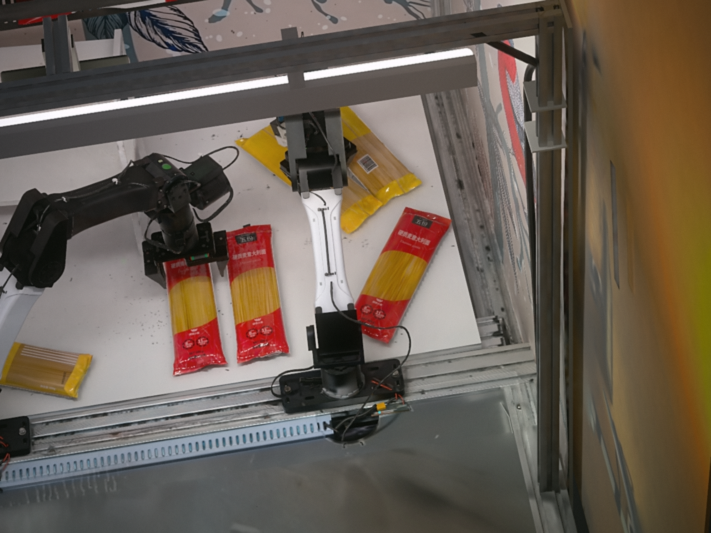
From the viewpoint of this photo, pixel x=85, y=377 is 3.60 metres away.
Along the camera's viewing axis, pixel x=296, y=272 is 3.72 metres out.
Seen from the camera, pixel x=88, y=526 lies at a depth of 3.40 metres.
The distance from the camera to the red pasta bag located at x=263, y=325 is 3.61 metres.
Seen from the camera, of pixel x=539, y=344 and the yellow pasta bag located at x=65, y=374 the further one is the yellow pasta bag located at x=65, y=374.
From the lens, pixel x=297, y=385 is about 3.53 metres away.
